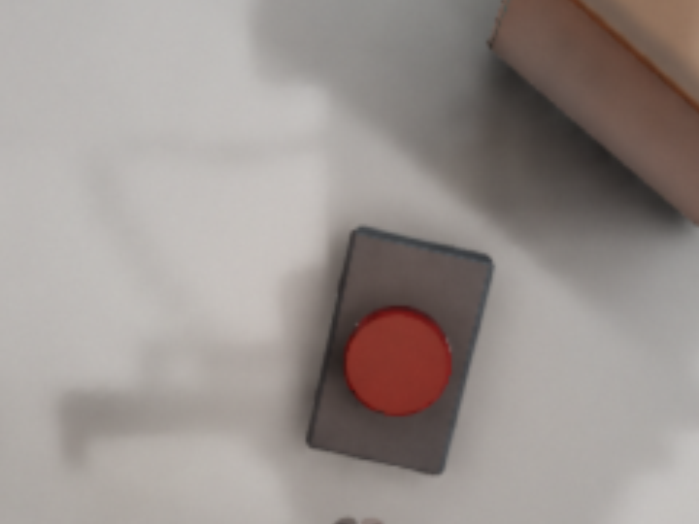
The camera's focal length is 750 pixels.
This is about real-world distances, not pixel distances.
est. distance point (97, 414) to point (173, 135): 72 mm.
point (394, 59) to point (1, 441) straight line: 136 mm.
point (33, 13) distance from lens: 184 mm.
camera depth of point (394, 59): 176 mm.
point (97, 414) z distance from camera: 191 mm.
point (557, 117) camera range: 174 mm.
